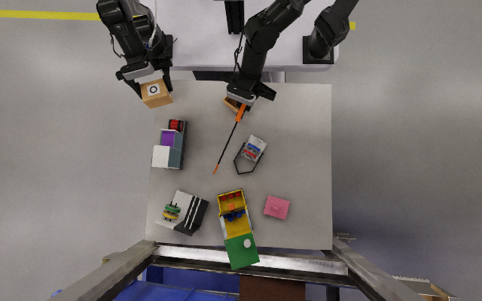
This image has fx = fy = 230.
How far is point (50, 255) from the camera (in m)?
1.54
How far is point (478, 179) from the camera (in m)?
1.52
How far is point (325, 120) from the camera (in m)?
0.78
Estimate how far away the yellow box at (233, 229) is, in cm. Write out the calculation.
Real size: about 8.9 cm
Edges: (223, 232), (252, 225)
Apparent size = sqrt((252 - 223)^2 + (232 - 225)^2) = 30 px
Distance = focal length * real size / apparent size = 230 * 8.9 / 30 = 68.2 cm
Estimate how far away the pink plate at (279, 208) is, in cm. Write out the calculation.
Real size: about 7.1 cm
Edges: (265, 204), (287, 210)
Apparent size = sqrt((287 - 265)^2 + (210 - 204)^2) = 23 px
Distance = focal length * real size / apparent size = 230 * 7.1 / 23 = 71.0 cm
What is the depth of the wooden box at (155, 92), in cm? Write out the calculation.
Real size: about 7.9 cm
Edges: (152, 80), (159, 106)
Apparent size = sqrt((159 - 152)^2 + (106 - 80)^2) = 27 px
Distance = focal length * real size / apparent size = 230 * 7.9 / 27 = 67.3 cm
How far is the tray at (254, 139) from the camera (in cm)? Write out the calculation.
Real size: about 13.4 cm
Edges: (238, 174), (259, 139)
Apparent size = sqrt((259 - 238)^2 + (174 - 139)^2) = 41 px
Distance = focal length * real size / apparent size = 230 * 13.4 / 41 = 75.2 cm
